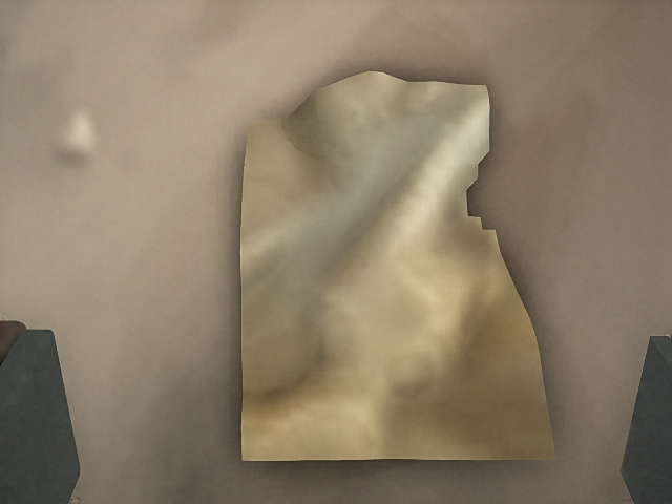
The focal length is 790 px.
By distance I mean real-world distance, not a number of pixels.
Distance of pixel [221, 415] relative to pixel [191, 314]? Round it.
Answer:
around 2 cm
checking depth order, pixel [8, 102] or pixel [534, 433] nearer the camera?
Answer:
pixel [534, 433]
What's the z-distance of pixel [471, 301] from the camera? Round it.
Answer:
around 13 cm
which is deeper pixel [221, 415] or pixel [335, 396]
Answer:
pixel [221, 415]
